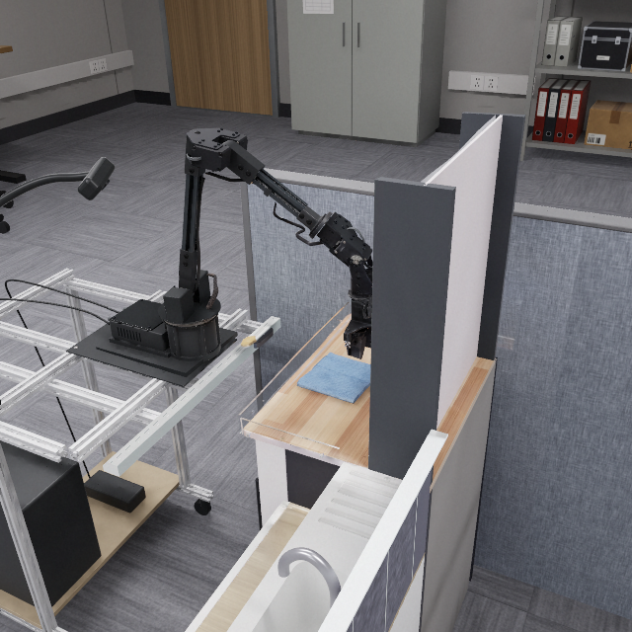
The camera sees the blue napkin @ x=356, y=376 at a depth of 113 cm.
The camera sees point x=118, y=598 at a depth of 149 cm.
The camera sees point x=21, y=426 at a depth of 202 cm.
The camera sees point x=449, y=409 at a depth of 106 cm.
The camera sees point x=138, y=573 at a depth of 155 cm.
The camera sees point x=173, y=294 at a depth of 112 cm.
